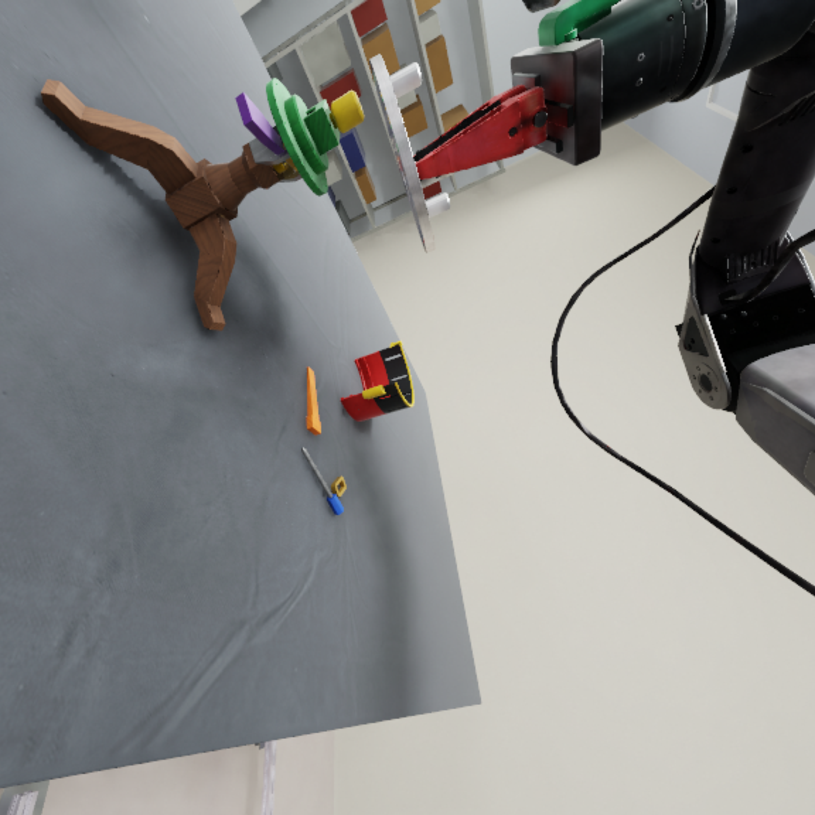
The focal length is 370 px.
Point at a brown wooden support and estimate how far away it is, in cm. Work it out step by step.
Position in the image: (208, 299)
Edge pixels: (211, 215), (218, 330)
Apparent span = √((218 − 211)² + (330 − 215)²) = 115 px
Real span ≈ 8.4 cm
Distance from the camera = focal length × real span / apparent span = 370 × 8.4 / 115 = 27.0 cm
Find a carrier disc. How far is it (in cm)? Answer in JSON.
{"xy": [412, 78], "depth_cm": 27.6}
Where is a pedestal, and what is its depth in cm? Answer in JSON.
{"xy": [183, 188], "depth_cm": 26.3}
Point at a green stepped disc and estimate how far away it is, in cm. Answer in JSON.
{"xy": [289, 113], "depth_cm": 23.1}
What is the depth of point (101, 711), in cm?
16.1
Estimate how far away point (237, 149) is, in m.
0.445
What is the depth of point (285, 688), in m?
0.268
